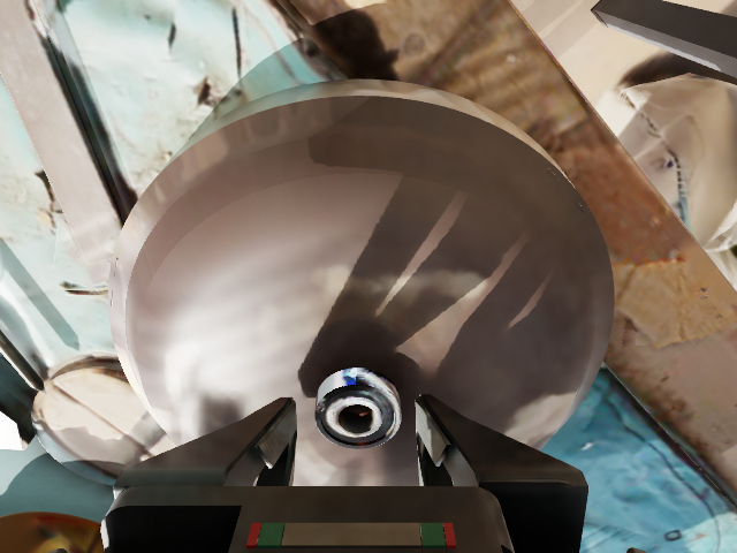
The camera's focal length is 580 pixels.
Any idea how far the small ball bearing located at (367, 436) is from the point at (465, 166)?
3.6 in
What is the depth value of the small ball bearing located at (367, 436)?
7.5 in
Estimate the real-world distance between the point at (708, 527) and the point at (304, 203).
11.4 in
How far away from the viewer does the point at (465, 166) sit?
6.7 in
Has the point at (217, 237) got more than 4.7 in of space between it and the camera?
Yes
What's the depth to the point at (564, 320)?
7.4 in
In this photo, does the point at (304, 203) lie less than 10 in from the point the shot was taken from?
Yes
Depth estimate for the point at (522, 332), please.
7.2 in
